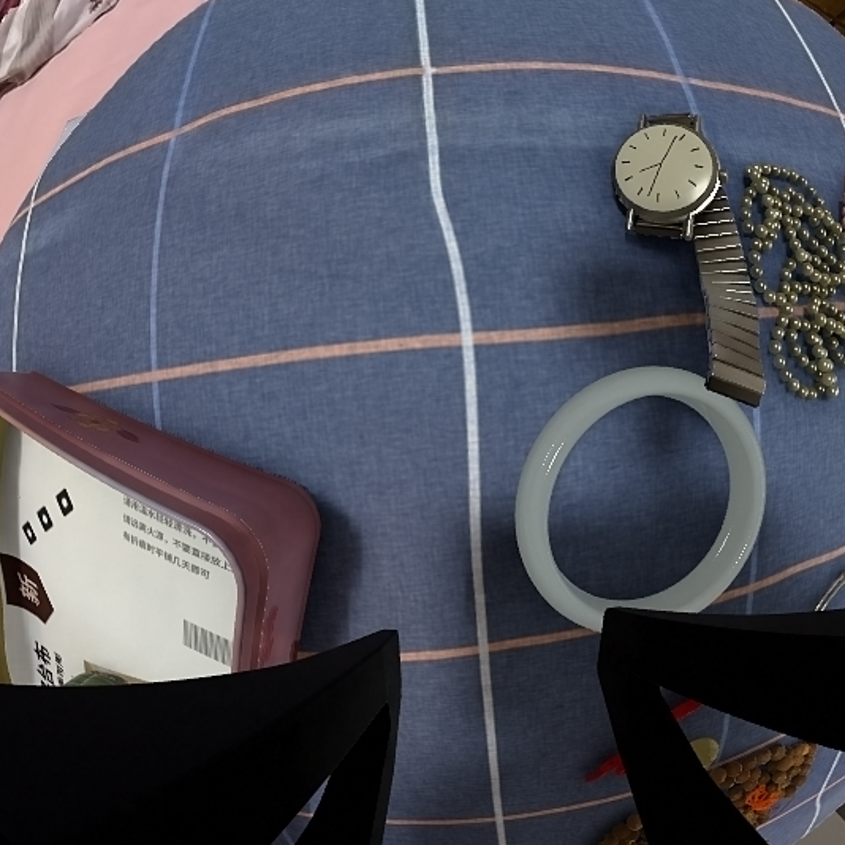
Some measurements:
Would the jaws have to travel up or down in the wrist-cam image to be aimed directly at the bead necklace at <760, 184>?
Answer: I'd say up.
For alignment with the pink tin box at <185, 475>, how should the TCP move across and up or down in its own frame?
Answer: Shift 7.4 centimetres left and 2.7 centimetres up.
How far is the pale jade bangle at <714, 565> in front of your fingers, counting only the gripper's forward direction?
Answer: Approximately 3.8 centimetres.
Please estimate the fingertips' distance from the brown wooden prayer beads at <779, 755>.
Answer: Estimated at 17.5 centimetres.
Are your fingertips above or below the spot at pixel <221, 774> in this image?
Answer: In the image, the fingertips are above the spot at pixel <221, 774>.
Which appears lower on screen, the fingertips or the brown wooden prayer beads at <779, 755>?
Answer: In the image, the brown wooden prayer beads at <779, 755> appears lower than the fingertips.
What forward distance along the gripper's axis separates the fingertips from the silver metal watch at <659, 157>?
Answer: That'd be 3.0 centimetres.
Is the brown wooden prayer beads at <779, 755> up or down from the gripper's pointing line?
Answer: Go down.
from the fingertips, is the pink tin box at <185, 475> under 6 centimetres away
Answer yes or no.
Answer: No.
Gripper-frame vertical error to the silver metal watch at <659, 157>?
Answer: Just 11.3 centimetres up.
